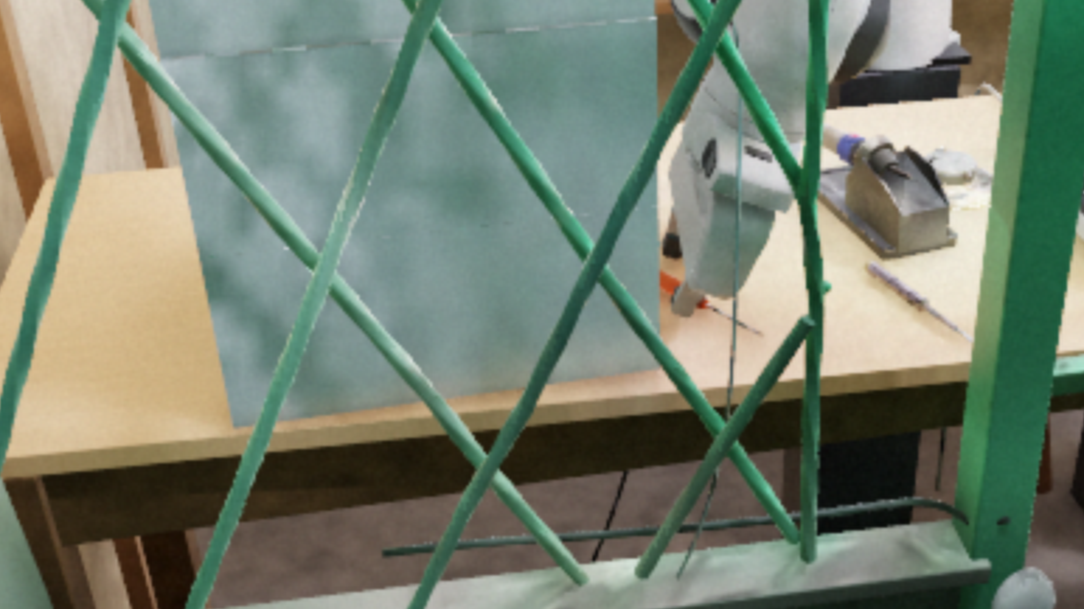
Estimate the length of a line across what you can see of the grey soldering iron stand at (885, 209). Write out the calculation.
True span ≈ 8.8 cm
Opposite edges: (859, 238), (929, 162)
Apparent span = √((929 - 859)² + (238 - 162)²) = 103 px
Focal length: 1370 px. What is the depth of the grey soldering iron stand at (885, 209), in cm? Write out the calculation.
Depth = focal length × true span / apparent span = 1370 × 8.8 / 103 = 117.0 cm
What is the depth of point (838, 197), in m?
1.229
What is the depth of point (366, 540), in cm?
199.8
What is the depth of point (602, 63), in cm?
87.7
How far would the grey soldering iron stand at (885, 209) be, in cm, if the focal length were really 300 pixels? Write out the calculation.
Depth = focal length × true span / apparent span = 300 × 8.8 / 103 = 25.6 cm
